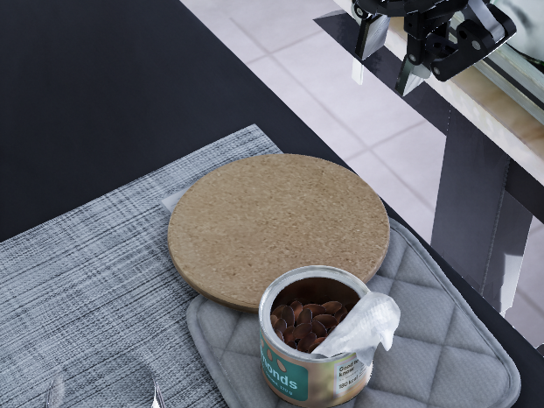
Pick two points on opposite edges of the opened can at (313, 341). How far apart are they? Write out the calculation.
Actual size ≈ 10.5 cm
Edges: (279, 399), (354, 275)
Apparent size = sqrt((354 - 279)^2 + (399 - 275)^2) = 145 px
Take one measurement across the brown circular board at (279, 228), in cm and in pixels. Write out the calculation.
Actual size ≈ 18.4 cm
Edges: (171, 258), (381, 200)
Apparent size = sqrt((381 - 171)^2 + (258 - 200)^2) = 218 px
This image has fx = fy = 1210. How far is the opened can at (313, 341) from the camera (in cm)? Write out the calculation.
Distance = focal length * actual size / apparent size = 1210 * 10.5 / 145 = 87.6 cm
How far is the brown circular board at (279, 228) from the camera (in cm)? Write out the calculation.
Distance = focal length * actual size / apparent size = 1210 * 18.4 / 218 = 102.1 cm
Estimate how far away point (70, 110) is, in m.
1.118
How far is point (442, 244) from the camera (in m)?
1.356
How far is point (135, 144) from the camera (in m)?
1.091
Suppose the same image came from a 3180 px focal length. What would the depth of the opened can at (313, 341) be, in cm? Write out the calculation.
Distance = focal length * actual size / apparent size = 3180 * 10.5 / 145 = 230.3 cm
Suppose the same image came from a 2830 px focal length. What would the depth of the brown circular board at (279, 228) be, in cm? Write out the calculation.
Distance = focal length * actual size / apparent size = 2830 * 18.4 / 218 = 238.9 cm
